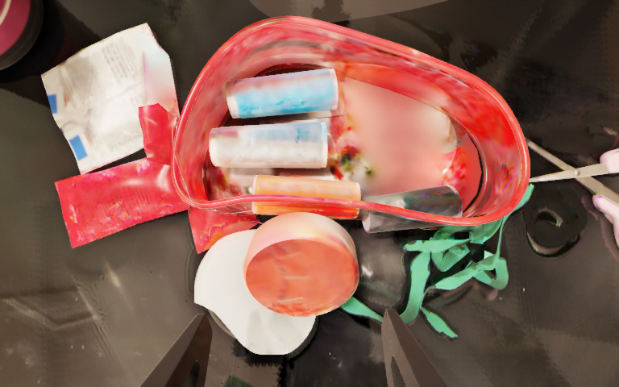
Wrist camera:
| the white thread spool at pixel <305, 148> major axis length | 55 mm |
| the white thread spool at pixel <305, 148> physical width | 21 mm |
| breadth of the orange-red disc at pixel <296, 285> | 49 mm |
